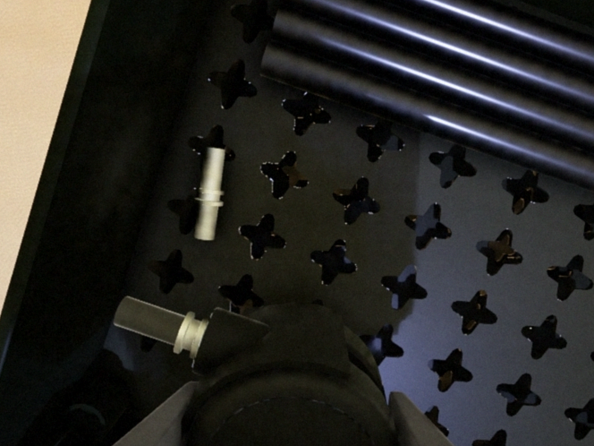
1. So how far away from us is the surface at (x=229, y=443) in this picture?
8.5 cm
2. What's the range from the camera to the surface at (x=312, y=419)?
8.4 cm
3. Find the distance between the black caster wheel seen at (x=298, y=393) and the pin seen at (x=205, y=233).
7.4 cm
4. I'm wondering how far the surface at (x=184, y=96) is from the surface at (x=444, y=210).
9.4 cm
